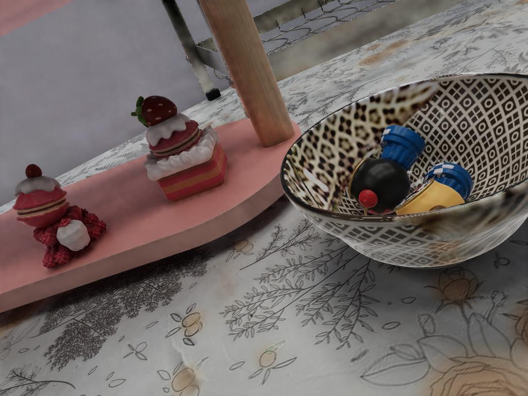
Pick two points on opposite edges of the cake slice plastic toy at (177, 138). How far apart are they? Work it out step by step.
Actual size ~ 7.1 cm
Endpoints: (162, 96), (197, 194)
Size in the image = sqrt((197 - 162)**2 + (194 - 96)**2) = 104 px
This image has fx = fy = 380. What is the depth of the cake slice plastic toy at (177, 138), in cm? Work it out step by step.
Distance = focal length * actual size / size in the image = 380 * 7.1 / 104 = 25.9 cm
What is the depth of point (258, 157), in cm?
29.1
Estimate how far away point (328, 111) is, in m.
0.395
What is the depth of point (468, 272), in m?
0.173
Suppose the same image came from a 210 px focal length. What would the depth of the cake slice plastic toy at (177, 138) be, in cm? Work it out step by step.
Distance = focal length * actual size / size in the image = 210 * 7.1 / 104 = 14.3 cm
